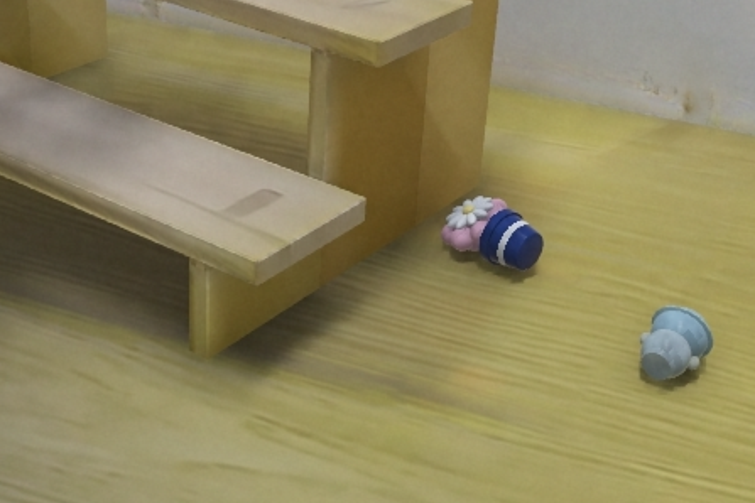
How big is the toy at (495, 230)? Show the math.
Real size ≈ 4.0 cm
Endpoints: (453, 214), (541, 249)
Apparent size = √((541 - 453)² + (249 - 214)²) = 95 px
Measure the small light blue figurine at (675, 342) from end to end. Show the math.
Real size ≈ 2.7 cm
Endpoints: (640, 342), (712, 342)
Apparent size = 712 - 640 = 72 px
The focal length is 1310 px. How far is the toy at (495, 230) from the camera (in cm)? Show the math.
Distance from the camera = focal length · real size / apparent size = 1310 · 4.0 / 95 = 55.2 cm
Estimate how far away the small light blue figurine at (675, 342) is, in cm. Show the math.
Distance from the camera = focal length · real size / apparent size = 1310 · 2.7 / 72 = 49.1 cm
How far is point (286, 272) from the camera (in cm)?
48.2
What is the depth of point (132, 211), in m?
0.450
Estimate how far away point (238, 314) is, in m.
0.464
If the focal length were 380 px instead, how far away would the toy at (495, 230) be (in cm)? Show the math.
Distance from the camera = focal length · real size / apparent size = 380 · 4.0 / 95 = 16.0 cm
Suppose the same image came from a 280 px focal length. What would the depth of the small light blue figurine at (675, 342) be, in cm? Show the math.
Distance from the camera = focal length · real size / apparent size = 280 · 2.7 / 72 = 10.5 cm
